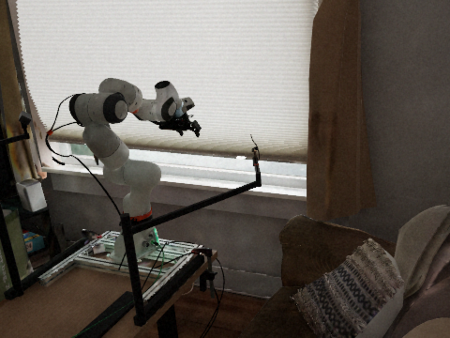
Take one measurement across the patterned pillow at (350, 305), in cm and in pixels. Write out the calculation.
Actual span ≈ 43.4 cm
Opposite edges: (314, 333), (399, 269)
Apparent span = sqrt((399 - 314)^2 + (333 - 269)^2) = 106 px
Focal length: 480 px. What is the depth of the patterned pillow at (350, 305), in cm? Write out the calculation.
Depth = focal length * actual span / apparent span = 480 * 43.4 / 106 = 196.5 cm
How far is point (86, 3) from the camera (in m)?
2.546
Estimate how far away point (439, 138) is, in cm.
233.6
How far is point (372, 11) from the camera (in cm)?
224.0
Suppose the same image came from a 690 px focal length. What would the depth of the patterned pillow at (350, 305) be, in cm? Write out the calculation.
Depth = focal length * actual span / apparent span = 690 * 43.4 / 106 = 282.5 cm
